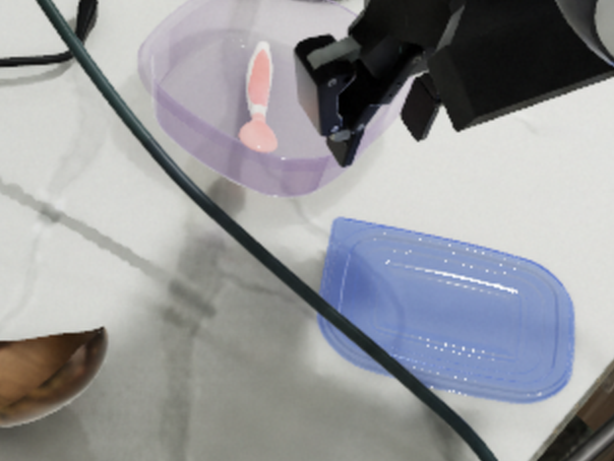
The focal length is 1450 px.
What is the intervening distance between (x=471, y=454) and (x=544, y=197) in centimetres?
22.5

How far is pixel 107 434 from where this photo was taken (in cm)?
80.3

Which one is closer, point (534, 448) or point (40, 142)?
point (534, 448)

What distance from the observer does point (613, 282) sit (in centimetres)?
94.9

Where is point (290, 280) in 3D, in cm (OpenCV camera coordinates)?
(-1.0, 2.9, 83.8)

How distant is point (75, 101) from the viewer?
0.975 meters

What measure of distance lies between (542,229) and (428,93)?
183 mm

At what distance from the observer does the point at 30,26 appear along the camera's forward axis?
1016mm

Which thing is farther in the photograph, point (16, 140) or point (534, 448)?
point (16, 140)

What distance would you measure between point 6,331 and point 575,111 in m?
0.452

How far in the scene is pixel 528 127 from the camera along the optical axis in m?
1.036

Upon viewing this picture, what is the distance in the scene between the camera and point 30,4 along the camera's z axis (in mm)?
1032

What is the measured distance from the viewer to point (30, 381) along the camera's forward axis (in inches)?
31.68

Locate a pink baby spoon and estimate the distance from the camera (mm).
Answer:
(260, 134), 905 mm

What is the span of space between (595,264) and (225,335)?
25.8 cm

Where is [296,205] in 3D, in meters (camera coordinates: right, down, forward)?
(-0.007, -0.016, 0.946)

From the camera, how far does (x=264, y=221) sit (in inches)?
36.68
